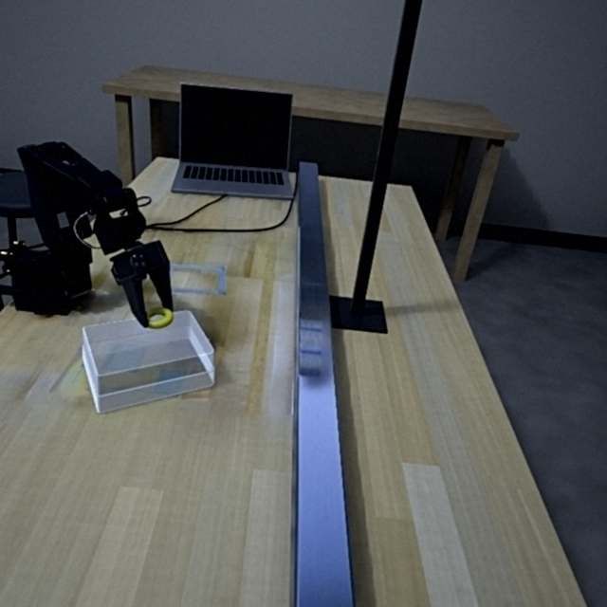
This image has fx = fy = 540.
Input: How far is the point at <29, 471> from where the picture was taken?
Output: about 22.3 in
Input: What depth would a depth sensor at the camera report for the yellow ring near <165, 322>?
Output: about 27.2 in
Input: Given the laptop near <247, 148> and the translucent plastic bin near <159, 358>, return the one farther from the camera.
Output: the laptop
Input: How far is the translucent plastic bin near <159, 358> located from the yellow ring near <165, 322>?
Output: about 1.9 in
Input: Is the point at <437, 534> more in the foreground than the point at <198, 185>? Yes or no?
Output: yes
